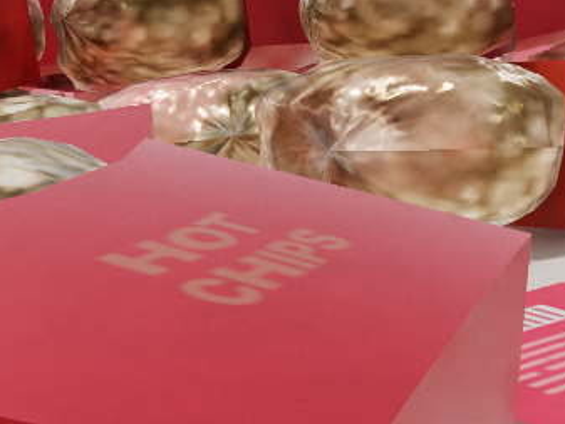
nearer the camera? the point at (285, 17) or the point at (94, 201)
The point at (94, 201)
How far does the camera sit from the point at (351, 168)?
8.0 in
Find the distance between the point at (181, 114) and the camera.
10.0 in
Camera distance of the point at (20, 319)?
2.3 in
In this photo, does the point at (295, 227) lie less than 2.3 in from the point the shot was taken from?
No
